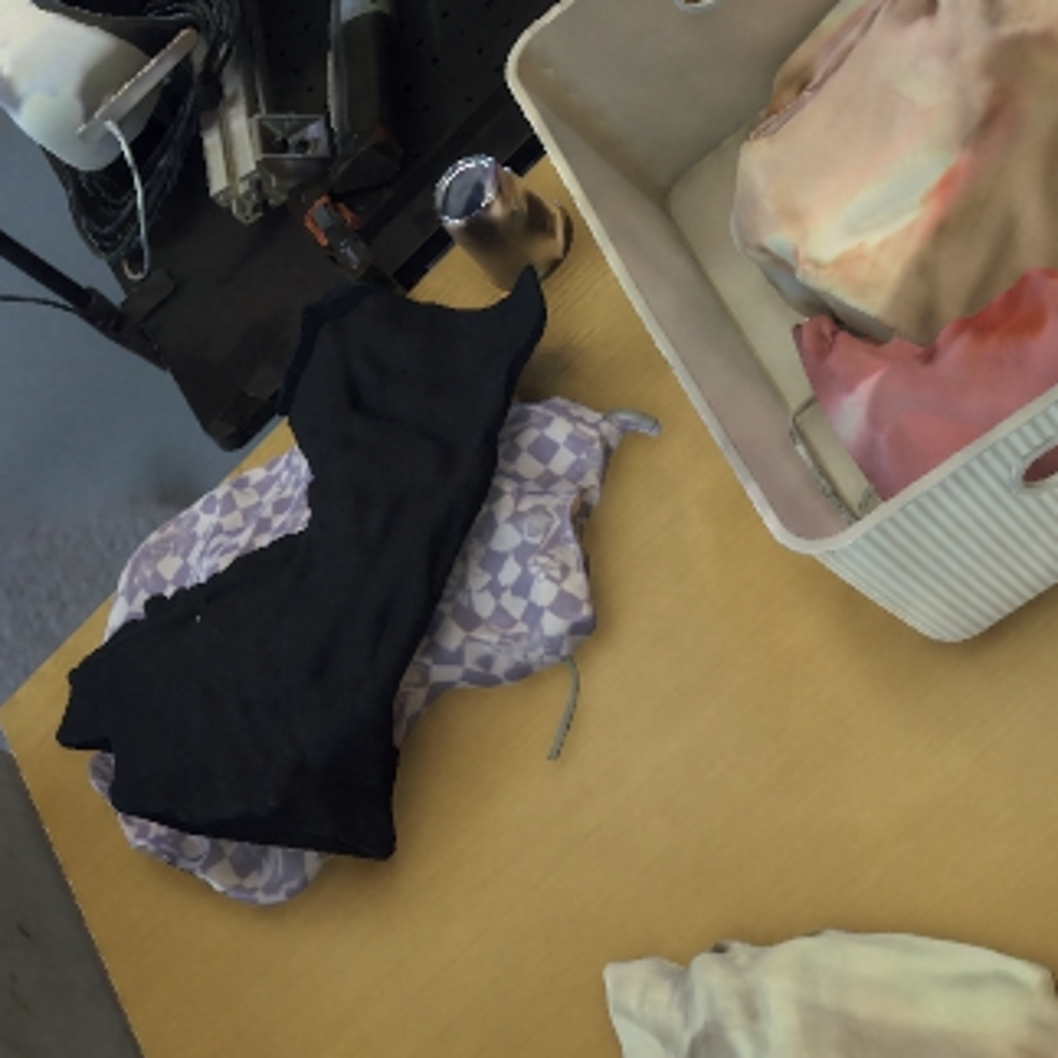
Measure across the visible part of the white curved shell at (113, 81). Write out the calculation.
Actual span ≈ 13.7 cm
Opposite edges: (34, 140), (195, 21)
Span in the image = √((195 − 34)² + (140 − 21)²) = 200 px
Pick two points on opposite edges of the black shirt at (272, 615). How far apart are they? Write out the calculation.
Actual span ≈ 33.7 cm
Opposite edges: (209, 838), (369, 282)
Span in the image = √((369 − 209)² + (838 − 282)²) = 579 px
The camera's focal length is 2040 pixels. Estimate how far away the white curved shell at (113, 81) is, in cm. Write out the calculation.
Depth = focal length × actual span ÷ span in the image = 2040 × 13.7 ÷ 200 = 139.7 cm
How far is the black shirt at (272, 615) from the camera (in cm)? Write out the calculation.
Depth = focal length × actual span ÷ span in the image = 2040 × 33.7 ÷ 579 = 118.7 cm
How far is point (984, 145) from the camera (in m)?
1.01
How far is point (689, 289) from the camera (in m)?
1.11
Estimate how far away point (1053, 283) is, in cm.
99.9
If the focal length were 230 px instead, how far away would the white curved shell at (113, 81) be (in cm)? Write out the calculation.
Depth = focal length × actual span ÷ span in the image = 230 × 13.7 ÷ 200 = 15.8 cm
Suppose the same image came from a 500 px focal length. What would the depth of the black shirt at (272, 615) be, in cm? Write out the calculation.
Depth = focal length × actual span ÷ span in the image = 500 × 33.7 ÷ 579 = 29.1 cm
